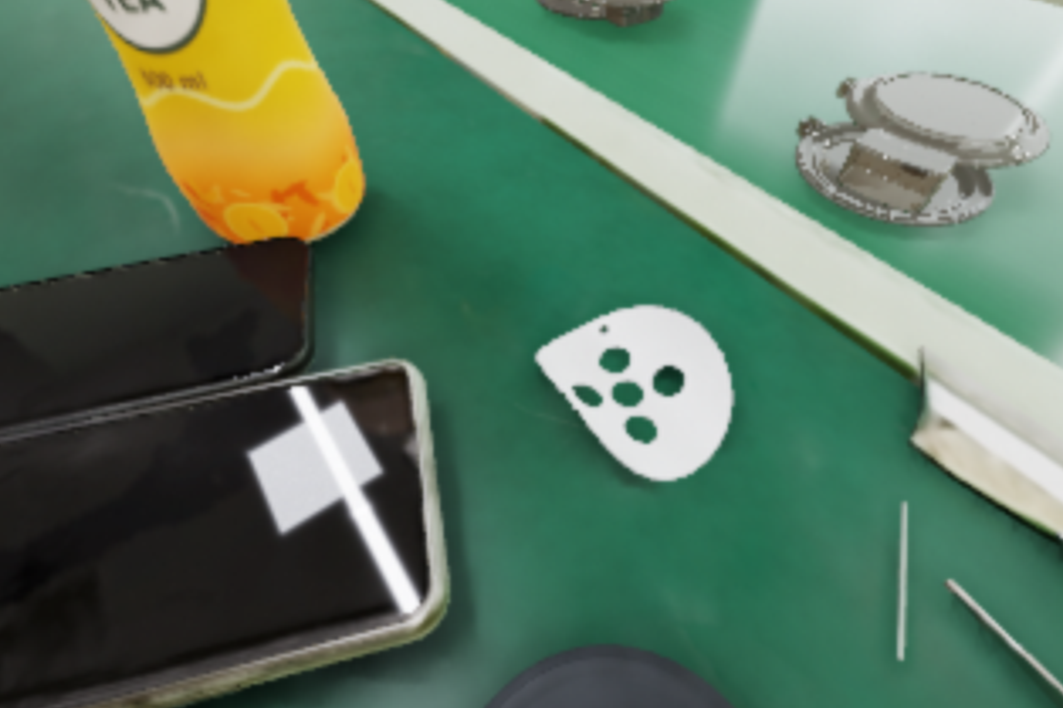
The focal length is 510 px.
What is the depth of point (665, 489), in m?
0.143
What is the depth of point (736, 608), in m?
0.125
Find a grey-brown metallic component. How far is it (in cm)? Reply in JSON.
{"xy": [925, 133], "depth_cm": 23.0}
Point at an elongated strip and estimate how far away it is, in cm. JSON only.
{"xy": [956, 445], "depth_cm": 14.6}
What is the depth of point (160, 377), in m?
0.152
